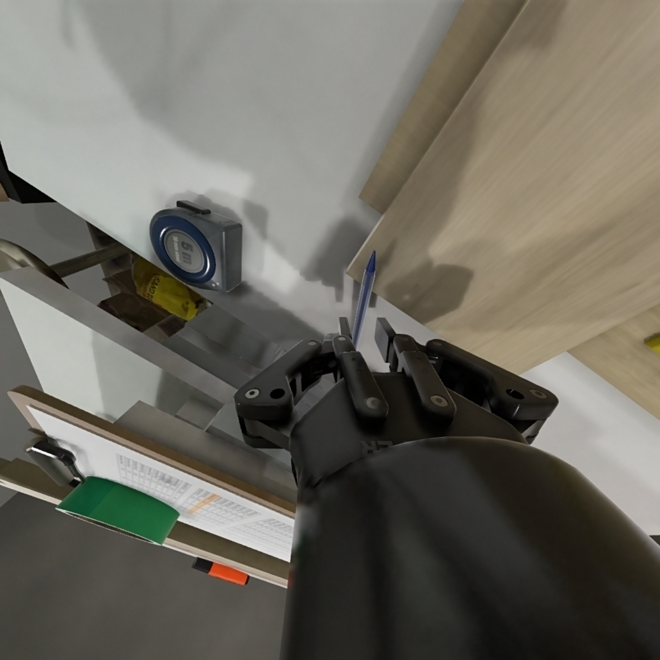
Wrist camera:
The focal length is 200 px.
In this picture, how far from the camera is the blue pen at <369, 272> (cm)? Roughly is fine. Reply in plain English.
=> The depth of the blue pen at <369, 272> is 13 cm.
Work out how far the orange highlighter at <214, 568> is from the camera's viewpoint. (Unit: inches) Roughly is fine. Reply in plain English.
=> Relative to the camera, the orange highlighter at <214, 568> sits at a depth of 16 in.
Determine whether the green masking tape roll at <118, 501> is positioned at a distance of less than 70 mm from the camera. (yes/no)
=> No.
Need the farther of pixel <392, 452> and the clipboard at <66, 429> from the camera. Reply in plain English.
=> Comparing the clipboard at <66, 429> and pixel <392, 452>, the more distant object is the clipboard at <66, 429>.
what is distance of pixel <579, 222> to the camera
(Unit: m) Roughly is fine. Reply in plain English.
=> Pixel <579, 222> appears at a camera distance of 0.11 m.
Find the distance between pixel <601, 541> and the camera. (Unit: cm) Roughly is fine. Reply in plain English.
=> In this image, the depth of pixel <601, 541> is roughly 3 cm.
